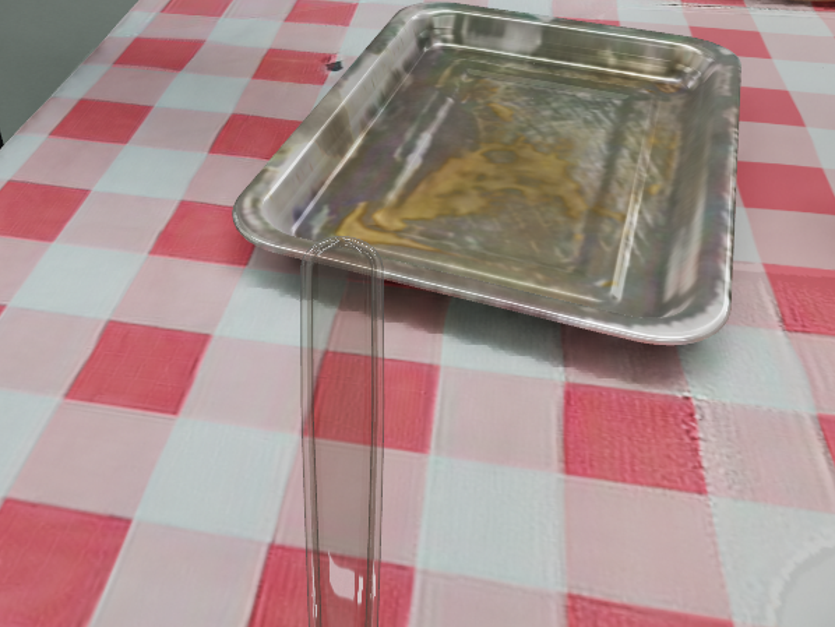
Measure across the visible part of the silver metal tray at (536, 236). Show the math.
Real span ≈ 18.4 cm
Edges: (318, 104), (735, 206)
Span in pixels = √((735 − 318)² + (206 − 104)²) = 429 px
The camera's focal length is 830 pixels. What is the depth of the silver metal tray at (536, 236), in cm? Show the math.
Distance from the camera = focal length × real span ÷ span in pixels = 830 × 18.4 ÷ 429 = 35.6 cm
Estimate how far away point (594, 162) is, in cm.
38.5
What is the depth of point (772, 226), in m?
0.35
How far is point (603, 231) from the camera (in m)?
0.34
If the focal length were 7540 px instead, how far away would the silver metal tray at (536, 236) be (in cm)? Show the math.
Distance from the camera = focal length × real span ÷ span in pixels = 7540 × 18.4 ÷ 429 = 323.4 cm
